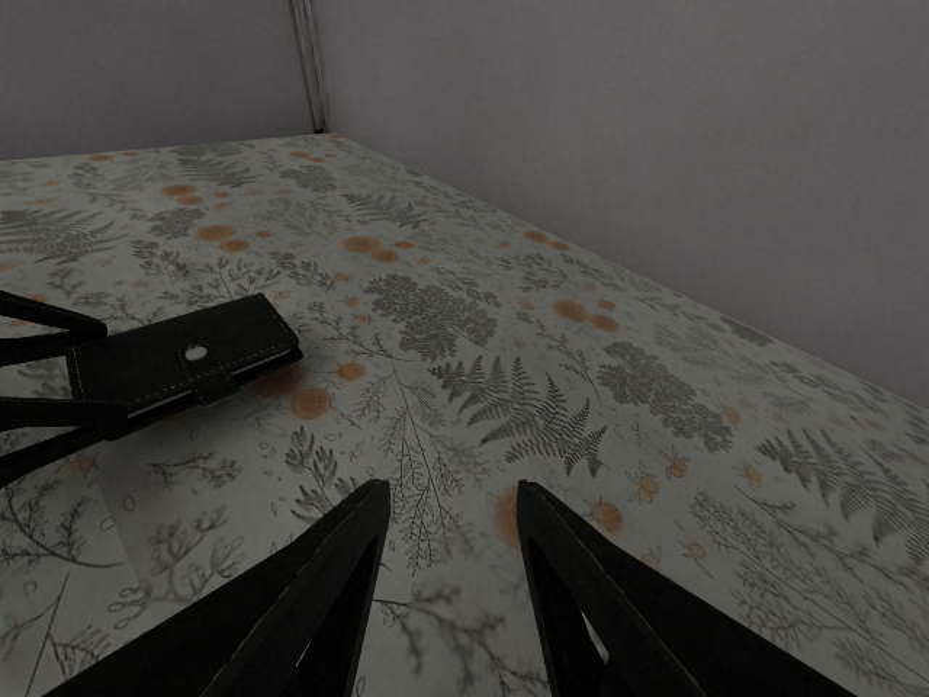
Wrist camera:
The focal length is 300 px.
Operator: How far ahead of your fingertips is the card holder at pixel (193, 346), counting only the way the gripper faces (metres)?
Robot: About 0.108 m, forward only.
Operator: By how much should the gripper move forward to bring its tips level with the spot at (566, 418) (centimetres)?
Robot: It's 14.4 cm.
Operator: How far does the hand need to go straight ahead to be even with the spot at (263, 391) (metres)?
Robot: 0.142 m in the pointing direction.
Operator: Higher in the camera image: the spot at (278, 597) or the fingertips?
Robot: The fingertips are higher in the camera image.
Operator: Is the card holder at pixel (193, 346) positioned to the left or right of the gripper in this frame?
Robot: From what I can see, left.
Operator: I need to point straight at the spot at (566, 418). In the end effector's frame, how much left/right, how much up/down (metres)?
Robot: Move the gripper 0.094 m right and 0.062 m down.
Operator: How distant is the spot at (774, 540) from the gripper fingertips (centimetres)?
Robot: Looks like 25.8 cm.
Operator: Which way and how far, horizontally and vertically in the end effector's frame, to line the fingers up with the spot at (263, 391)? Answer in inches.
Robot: The alignment correction needed for the spot at (263, 391) in the gripper's frame is 5.8 in left and 1.2 in down.
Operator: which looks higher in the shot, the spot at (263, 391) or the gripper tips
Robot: The spot at (263, 391) is higher in the shot.
